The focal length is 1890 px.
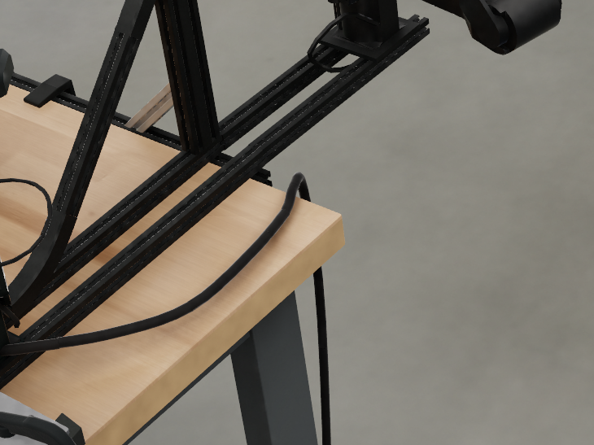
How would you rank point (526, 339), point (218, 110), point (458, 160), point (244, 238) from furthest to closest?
point (218, 110) > point (458, 160) > point (526, 339) > point (244, 238)

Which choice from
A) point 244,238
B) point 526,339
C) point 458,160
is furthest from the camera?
point 458,160

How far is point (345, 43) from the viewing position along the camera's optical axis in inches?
81.64

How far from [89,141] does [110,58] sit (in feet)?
0.270

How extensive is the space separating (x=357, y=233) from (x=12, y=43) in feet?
3.354

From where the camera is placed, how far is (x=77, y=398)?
1705 millimetres

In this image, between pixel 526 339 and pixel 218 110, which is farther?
pixel 218 110

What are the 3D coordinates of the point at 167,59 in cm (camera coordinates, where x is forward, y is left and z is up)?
(188.9, 13.0, 16.2)

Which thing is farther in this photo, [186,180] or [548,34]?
[548,34]

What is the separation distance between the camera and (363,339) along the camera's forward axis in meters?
3.070

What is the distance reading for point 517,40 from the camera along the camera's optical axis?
1823 millimetres

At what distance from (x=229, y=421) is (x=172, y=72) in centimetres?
115.4

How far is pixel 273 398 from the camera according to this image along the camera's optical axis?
6.484 ft

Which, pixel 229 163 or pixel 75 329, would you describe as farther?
pixel 229 163

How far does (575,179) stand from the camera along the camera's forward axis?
10.960ft

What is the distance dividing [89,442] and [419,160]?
1.845 m

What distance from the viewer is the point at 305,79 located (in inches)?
81.17

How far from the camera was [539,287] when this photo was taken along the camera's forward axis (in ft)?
10.241

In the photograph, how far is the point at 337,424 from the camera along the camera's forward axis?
9.584 feet

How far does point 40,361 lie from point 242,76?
2022 mm

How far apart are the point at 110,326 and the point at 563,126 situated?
1836mm

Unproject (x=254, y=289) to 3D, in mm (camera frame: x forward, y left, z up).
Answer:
(1799, 41, -63)

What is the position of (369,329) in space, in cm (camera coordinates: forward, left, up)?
(308.9, -11.8, -17.4)
